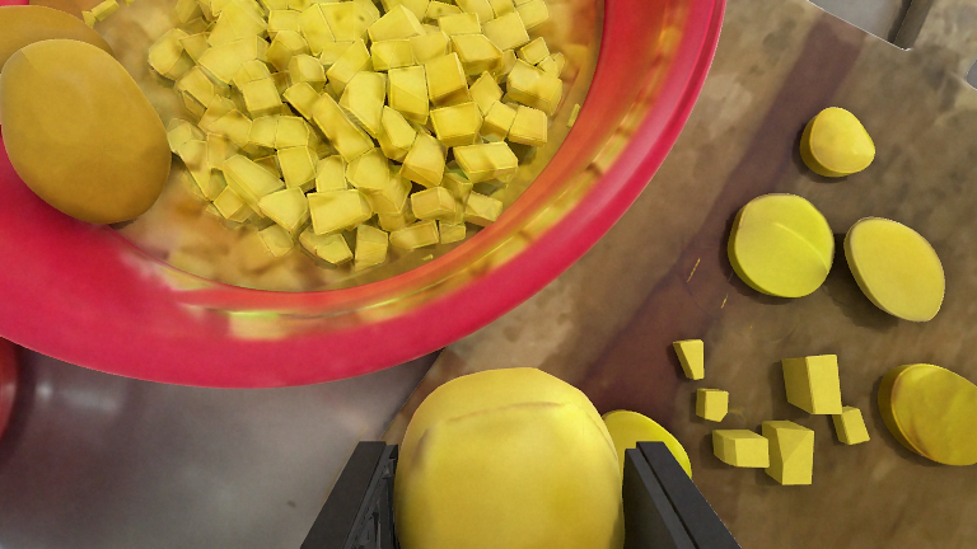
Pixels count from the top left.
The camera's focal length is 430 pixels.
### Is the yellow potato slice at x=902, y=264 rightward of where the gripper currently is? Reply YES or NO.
YES.

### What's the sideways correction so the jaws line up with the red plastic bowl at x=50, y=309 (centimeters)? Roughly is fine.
That's 17 cm to the left.

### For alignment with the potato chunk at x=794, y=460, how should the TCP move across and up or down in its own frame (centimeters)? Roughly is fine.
The gripper should go 15 cm to the right and 6 cm down.

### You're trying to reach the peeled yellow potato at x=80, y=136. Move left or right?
Left, as far as I can tell.

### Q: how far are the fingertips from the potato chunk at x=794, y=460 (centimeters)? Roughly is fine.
About 19 cm from the potato chunk at x=794, y=460.

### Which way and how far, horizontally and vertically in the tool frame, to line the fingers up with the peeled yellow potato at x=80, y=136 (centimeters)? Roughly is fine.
Aligning the claw with the peeled yellow potato at x=80, y=136 in gripper coordinates takes 18 cm to the left and 9 cm up.

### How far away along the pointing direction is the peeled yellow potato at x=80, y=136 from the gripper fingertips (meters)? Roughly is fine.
0.10 m from the fingertips.

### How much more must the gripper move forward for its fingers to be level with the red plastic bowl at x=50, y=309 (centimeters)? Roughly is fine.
The red plastic bowl at x=50, y=309: 6 cm.

